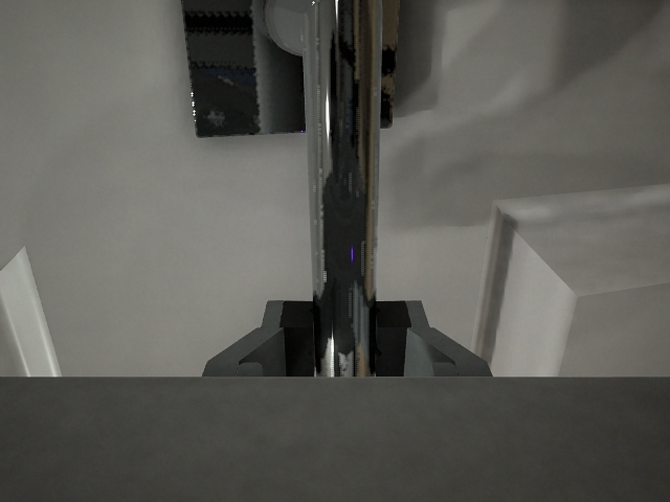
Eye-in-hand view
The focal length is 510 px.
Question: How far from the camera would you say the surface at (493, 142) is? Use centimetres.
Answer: Looks like 20 cm.

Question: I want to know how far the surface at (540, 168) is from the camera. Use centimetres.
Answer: About 21 cm.

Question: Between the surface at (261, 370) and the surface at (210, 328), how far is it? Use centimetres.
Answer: It comes to 8 cm.

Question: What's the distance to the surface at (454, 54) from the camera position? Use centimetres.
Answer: About 18 cm.

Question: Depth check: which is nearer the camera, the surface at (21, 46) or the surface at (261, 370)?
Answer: The surface at (261, 370) sits closer.

